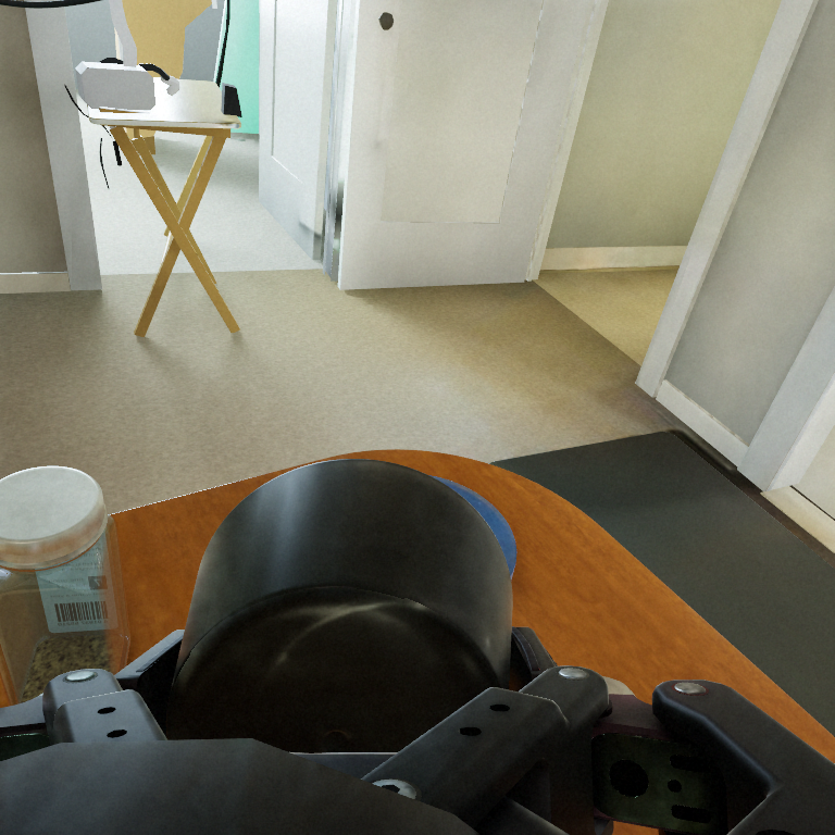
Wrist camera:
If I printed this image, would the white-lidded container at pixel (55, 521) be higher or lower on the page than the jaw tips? higher
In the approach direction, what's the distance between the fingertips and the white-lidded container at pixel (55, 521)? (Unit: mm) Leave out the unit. 68
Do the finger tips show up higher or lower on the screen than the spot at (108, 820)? higher
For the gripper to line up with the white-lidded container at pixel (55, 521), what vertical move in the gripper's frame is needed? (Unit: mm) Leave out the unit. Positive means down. -26
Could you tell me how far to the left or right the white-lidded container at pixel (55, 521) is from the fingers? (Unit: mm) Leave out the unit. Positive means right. -114
